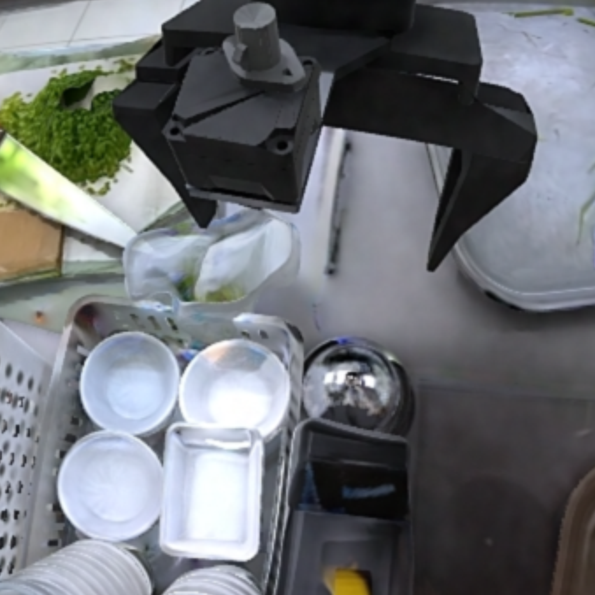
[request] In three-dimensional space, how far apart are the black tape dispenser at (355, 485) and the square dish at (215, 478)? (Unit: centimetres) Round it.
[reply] About 10 cm apart.
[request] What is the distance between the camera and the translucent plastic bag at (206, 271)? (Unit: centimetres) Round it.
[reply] Roughly 38 cm from the viewpoint.
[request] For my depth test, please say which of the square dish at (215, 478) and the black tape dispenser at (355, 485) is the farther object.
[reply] The square dish is further.
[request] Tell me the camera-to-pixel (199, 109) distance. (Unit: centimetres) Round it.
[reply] About 10 cm from the camera.
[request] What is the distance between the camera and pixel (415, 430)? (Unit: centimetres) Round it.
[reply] 37 cm or so.
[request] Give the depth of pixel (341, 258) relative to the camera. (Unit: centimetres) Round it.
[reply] 42 cm, roughly.
